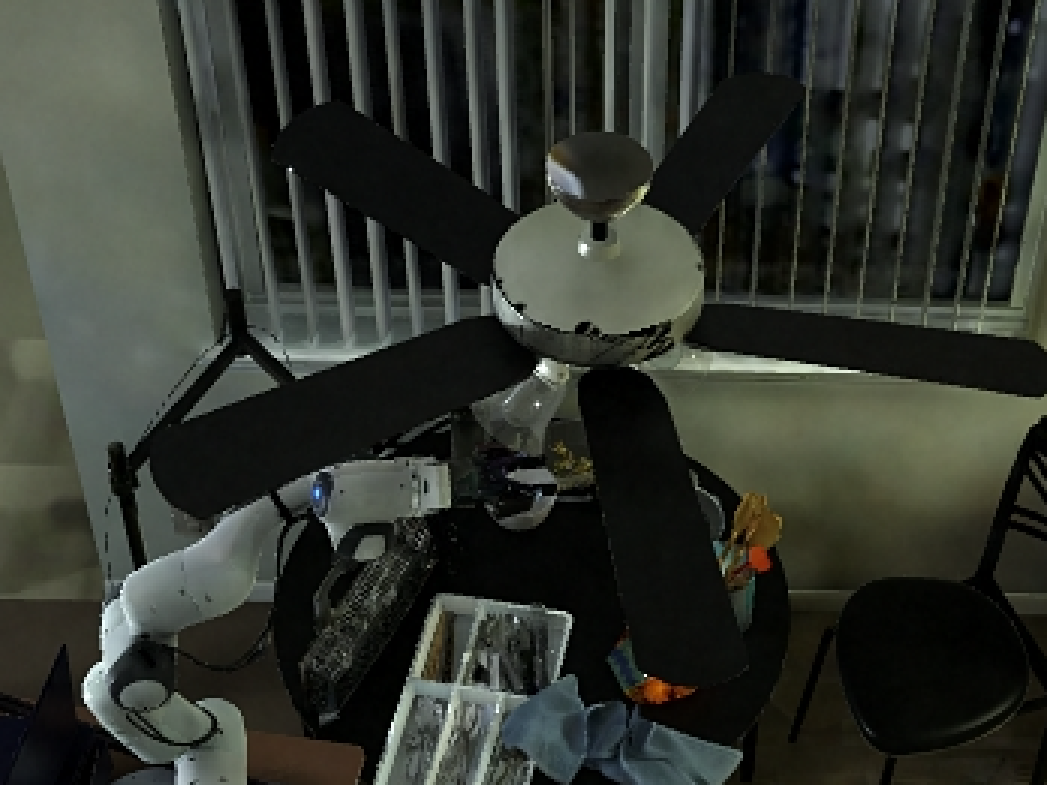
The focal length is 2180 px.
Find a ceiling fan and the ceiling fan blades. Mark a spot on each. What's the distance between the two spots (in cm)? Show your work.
Ceiling fan: pixel (618, 251), depth ≈ 298.1 cm
Ceiling fan blades: pixel (254, 464), depth ≈ 287.7 cm
Gap across the image ≈ 55.7 cm
Depth gap = 298.1 − 287.7 = 10.4 cm
Total distance = √(gap across the image² + depth gap²) = √(55.7² + 10.4²) = 56.7 cm
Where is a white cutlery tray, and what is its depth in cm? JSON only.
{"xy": [404, 711], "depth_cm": 428.0}
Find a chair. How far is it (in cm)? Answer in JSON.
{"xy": [889, 648], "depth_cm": 480.6}
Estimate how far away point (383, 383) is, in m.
2.97
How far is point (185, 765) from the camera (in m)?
3.48
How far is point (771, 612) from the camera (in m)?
4.52
